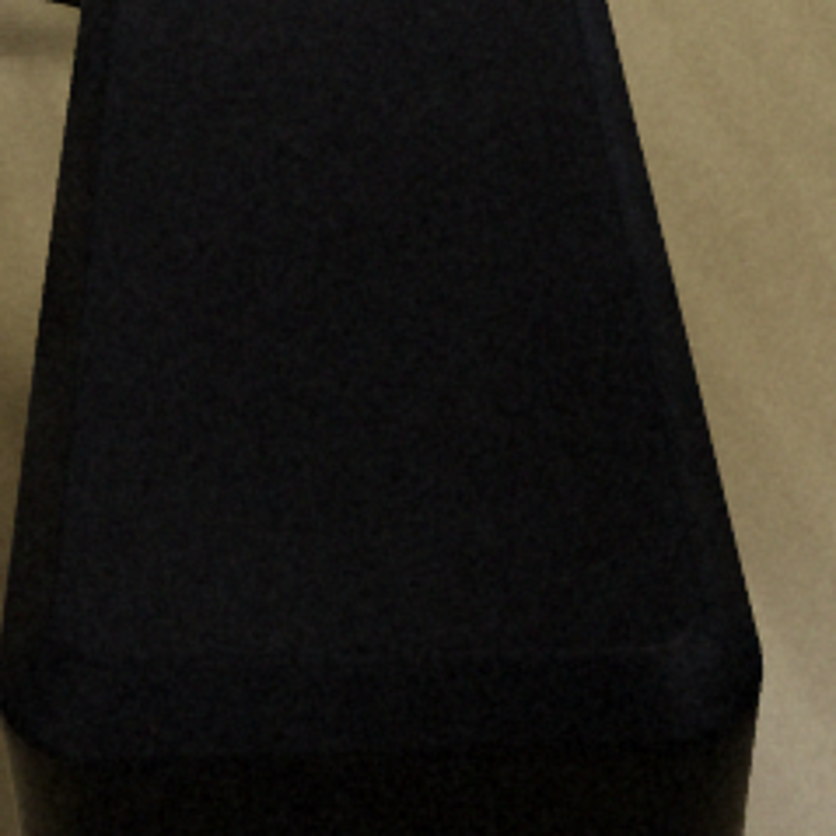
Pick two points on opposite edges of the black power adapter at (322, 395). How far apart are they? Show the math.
True span ≈ 2.9 cm
Endpoints: (28, 395), (699, 395)
Span in pixels = 699 - 28 = 671 px
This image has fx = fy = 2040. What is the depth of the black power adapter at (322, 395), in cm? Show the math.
Depth = focal length · true span / span in pixels = 2040 · 2.9 / 671 = 8.8 cm
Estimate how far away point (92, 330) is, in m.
0.092
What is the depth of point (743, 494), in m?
0.168
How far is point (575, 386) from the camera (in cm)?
8.7
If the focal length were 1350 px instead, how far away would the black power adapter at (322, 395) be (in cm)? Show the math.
Depth = focal length · true span / span in pixels = 1350 · 2.9 / 671 = 5.8 cm
